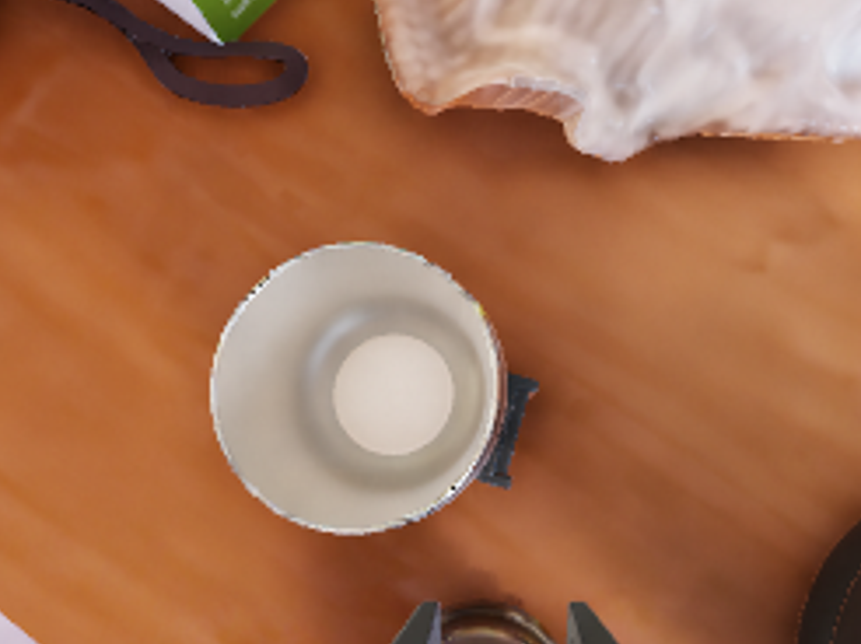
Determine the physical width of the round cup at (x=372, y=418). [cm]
roughly 7.5 cm
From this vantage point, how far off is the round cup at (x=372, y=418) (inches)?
roughly 7.4 in
